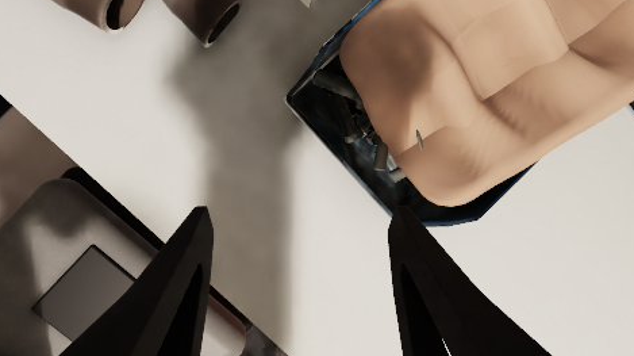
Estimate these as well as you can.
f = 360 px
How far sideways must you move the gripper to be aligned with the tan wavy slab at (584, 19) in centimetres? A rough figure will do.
13 centimetres to the right
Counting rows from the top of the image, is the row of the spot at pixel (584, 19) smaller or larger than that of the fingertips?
smaller
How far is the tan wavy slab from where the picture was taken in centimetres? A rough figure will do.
17 centimetres
